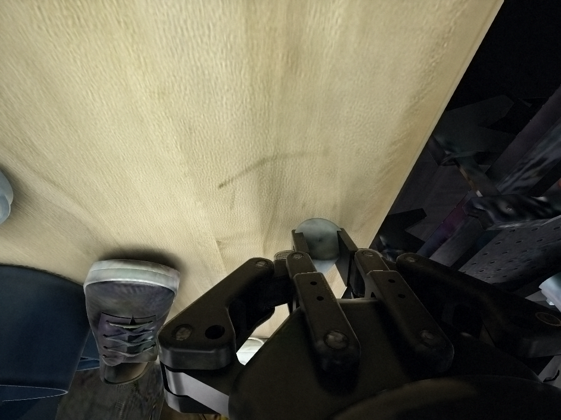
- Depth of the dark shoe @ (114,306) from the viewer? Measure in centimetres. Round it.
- 23 cm
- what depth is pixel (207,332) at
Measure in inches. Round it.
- 3 in
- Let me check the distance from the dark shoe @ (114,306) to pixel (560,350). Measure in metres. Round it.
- 0.28 m
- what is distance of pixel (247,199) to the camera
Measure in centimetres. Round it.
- 19 cm
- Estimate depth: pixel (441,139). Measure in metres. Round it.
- 0.26 m
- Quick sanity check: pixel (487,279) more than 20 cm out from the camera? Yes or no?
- yes
